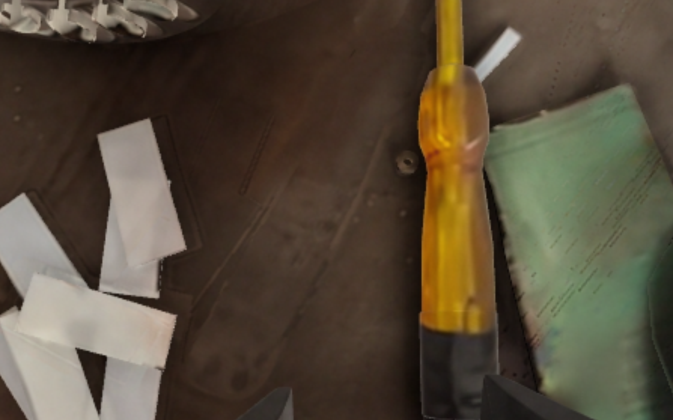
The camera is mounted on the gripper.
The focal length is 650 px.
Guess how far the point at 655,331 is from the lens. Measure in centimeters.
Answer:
15.5
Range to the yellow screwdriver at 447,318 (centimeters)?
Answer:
14.4
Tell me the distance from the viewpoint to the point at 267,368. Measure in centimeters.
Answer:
16.1
